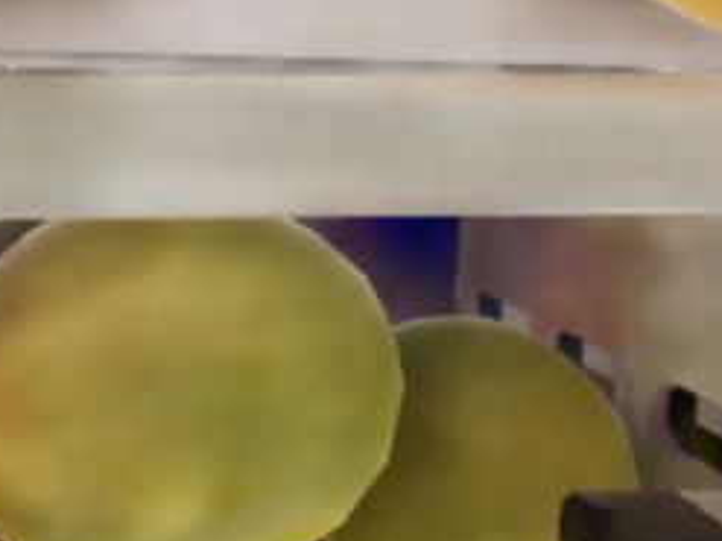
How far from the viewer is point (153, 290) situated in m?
0.128

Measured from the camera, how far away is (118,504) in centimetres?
12.7

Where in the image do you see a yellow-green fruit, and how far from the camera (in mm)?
[77, 419], 124 mm

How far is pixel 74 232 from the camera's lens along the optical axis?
13.7 cm

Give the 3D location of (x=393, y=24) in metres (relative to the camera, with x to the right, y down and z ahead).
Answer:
(0.003, -0.025, 0.106)

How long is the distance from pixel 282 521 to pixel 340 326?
0.085 feet

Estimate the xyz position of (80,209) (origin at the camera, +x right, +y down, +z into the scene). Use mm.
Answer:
(-28, -6, 101)

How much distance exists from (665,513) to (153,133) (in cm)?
5.8

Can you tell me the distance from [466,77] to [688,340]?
0.095m

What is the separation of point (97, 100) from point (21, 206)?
13 mm

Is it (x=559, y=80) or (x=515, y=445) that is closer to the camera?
(x=559, y=80)

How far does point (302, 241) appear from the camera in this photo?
146 millimetres

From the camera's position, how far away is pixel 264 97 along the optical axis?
0.104 meters

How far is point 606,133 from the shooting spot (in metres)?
0.113

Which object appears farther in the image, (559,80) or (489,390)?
(489,390)

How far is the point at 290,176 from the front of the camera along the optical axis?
0.346ft

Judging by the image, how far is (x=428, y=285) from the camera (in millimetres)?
269
